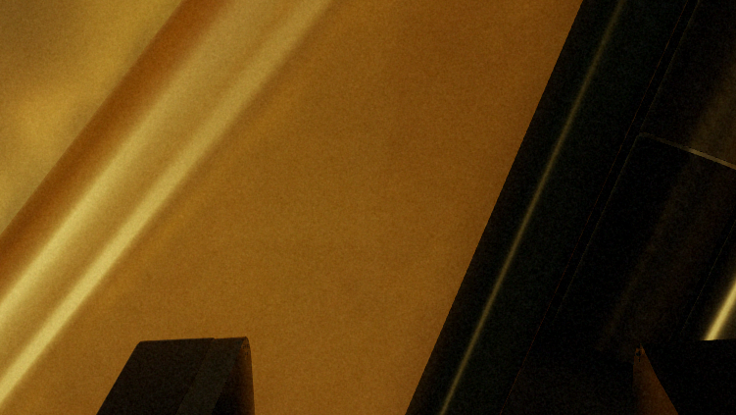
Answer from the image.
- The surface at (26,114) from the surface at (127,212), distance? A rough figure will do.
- ~18 cm.
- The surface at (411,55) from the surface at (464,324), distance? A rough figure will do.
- ~5 cm.
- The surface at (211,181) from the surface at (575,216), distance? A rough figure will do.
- ~7 cm.
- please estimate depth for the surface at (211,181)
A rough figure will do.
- ~17 cm.
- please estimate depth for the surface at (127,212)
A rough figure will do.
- ~17 cm.
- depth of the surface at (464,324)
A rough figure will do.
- ~12 cm.
